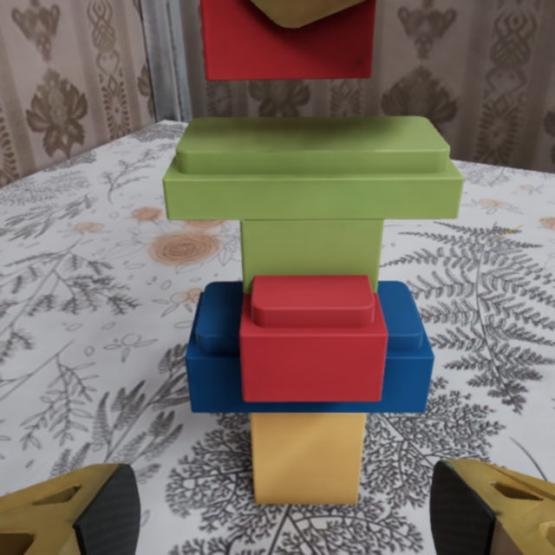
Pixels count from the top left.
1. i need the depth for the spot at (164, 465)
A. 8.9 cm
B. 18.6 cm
B
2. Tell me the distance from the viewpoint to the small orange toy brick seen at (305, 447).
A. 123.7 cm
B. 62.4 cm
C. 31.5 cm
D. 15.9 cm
D
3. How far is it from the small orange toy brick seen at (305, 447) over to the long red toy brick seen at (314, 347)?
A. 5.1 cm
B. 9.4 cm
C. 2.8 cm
A
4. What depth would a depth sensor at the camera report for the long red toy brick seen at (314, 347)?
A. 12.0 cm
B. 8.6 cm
A
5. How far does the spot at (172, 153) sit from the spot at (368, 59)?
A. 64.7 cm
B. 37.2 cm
B
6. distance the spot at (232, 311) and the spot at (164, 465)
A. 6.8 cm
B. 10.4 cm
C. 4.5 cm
A
